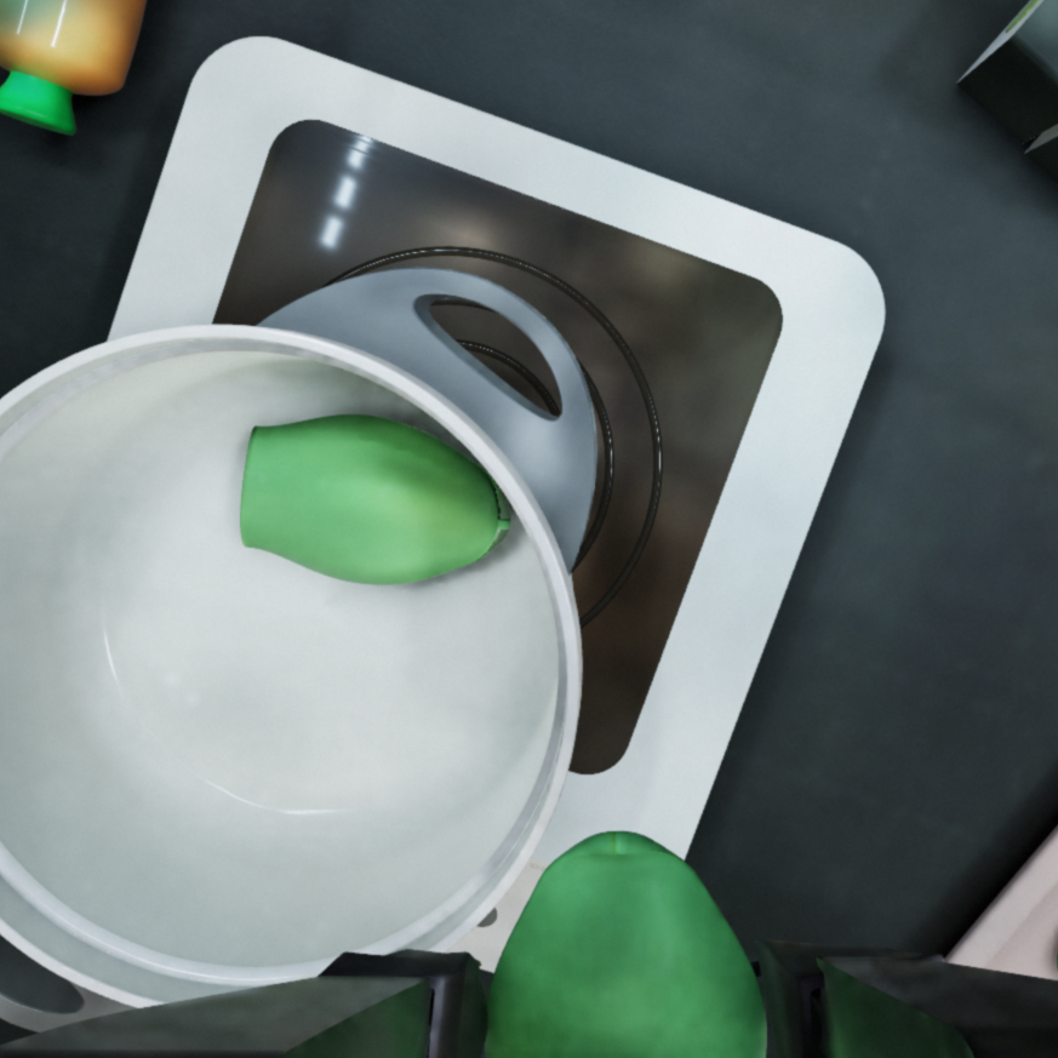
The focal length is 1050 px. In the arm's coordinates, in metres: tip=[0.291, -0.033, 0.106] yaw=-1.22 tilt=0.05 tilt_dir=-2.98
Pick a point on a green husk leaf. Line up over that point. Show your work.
Green husk leaf: pixel (356, 489)
Going straight down, the gripper lands at: (623, 726)
Error right in the picture ≈ -0.053 m
Error up in the picture ≈ 0.053 m
Picture right, in the arm's axes = (cos(yaw), sin(yaw)) = (cos(-1.22), sin(-1.22)) = (0.344, -0.939)
Picture up, in the arm's axes = (-sin(yaw), cos(yaw)) = (0.939, 0.344)
Move = error right × picture right + error up × picture up = -0.053 × (0.344, -0.939) + 0.053 × (0.939, 0.344) = (0.032, 0.068) m
New position = tip + move = (0.291, -0.033) + (0.032, 0.068) = (0.323, 0.035) m
Distance to move = √(0.032² + 0.068²) = 0.075 m
Already lined up (within 0.02 m)? 0.075 ≥ 0.02, so no
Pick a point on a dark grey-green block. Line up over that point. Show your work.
Dark grey-green block: pixel (1057, 52)
Going straight down, the gripper lands at: (623, 726)
Error right in the picture ≈ 0.088 m
Error up in the picture ≈ 0.140 m
Picture right, in the arm's axes = (cos(yaw), sin(yaw)) = (cos(-1.22), sin(-1.22)) = (0.344, -0.939)
Picture up, in the arm's axes = (-sin(yaw), cos(yaw)) = (0.939, 0.344)
Move = error right × picture right + error up × picture up = 0.088 × (0.344, -0.939) + 0.140 × (0.939, 0.344) = (0.162, -0.034) m
New position = tip + move = (0.291, -0.033) + (0.162, -0.034) = (0.453, -0.067) m
Distance to move = √(0.162² + (-0.034)²) = 0.166 m
Already lined up (within 0.02 m)? 0.166 ≥ 0.02, so no
